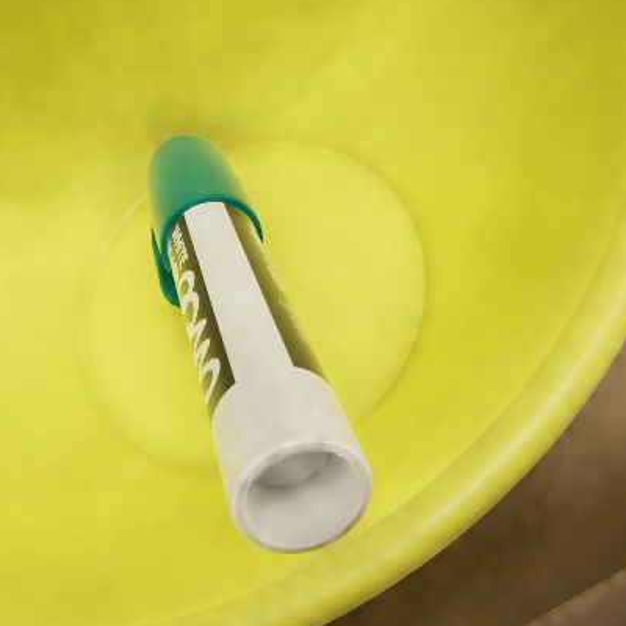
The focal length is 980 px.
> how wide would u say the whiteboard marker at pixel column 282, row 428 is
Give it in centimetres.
My estimate is 1.7 centimeters.
